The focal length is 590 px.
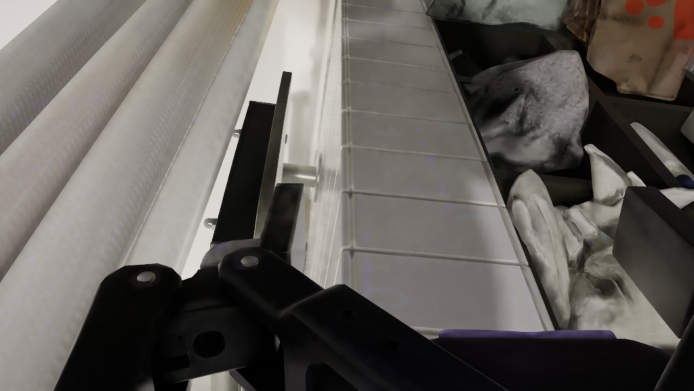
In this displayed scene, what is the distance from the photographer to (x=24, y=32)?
584 millimetres

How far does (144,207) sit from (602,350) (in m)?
0.439

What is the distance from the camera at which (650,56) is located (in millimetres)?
883

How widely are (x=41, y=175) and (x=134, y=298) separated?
0.374 m

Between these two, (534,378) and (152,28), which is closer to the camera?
(534,378)

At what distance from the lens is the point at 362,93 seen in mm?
648

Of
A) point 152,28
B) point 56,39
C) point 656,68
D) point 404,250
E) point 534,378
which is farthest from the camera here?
point 656,68

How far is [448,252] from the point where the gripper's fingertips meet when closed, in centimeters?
26.9

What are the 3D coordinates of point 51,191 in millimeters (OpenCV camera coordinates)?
(-218, -3, 435)

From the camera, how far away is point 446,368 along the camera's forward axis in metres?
0.081

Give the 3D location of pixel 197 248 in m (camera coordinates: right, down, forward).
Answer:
(-0.370, 0.132, 1.464)

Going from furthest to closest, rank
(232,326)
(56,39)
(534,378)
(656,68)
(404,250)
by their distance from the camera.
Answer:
(656,68) → (56,39) → (404,250) → (232,326) → (534,378)

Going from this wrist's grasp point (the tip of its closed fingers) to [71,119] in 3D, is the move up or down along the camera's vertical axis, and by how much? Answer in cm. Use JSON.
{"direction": "up", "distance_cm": 6.3}

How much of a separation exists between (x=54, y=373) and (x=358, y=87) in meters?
0.437

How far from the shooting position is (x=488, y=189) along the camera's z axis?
1.686ft

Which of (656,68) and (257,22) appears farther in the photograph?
(656,68)

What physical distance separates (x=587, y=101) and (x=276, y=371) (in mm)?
732

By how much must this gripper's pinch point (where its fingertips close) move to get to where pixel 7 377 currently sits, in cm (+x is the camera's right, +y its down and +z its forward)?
(-20.0, 8.9, 12.2)

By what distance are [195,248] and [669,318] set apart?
1.405 m

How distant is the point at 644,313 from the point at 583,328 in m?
0.045

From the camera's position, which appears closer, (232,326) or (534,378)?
(534,378)

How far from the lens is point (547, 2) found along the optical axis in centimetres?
101.0

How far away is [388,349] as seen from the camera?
0.085 metres

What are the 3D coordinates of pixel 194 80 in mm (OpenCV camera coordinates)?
(-173, -130, 668)

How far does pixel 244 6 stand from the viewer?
98.3 cm

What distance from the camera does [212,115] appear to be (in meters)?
0.509

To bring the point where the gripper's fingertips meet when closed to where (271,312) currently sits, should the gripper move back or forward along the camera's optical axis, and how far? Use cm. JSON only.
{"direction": "back", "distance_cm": 7.2}
